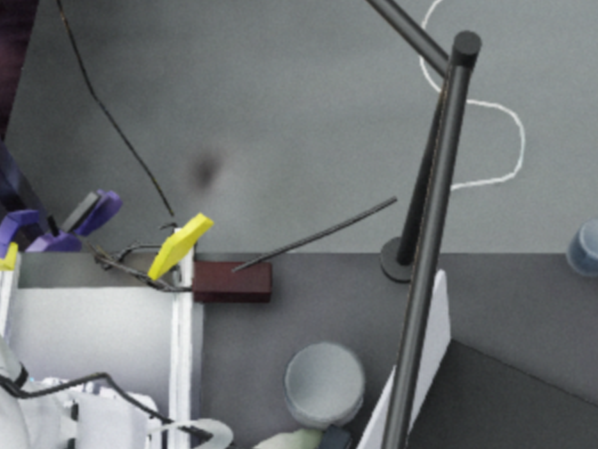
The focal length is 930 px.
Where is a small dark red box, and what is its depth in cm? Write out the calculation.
Pixel: (212, 278)
Edge pixels: (192, 281), (271, 281)
Span in the image = 271 - 192 = 79 px
True span ≈ 10.8 cm
Distance = focal length × true span / span in the image = 930 × 10.8 / 79 = 127.1 cm
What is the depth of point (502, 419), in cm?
125.2
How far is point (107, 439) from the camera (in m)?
1.147
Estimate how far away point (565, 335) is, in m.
1.319
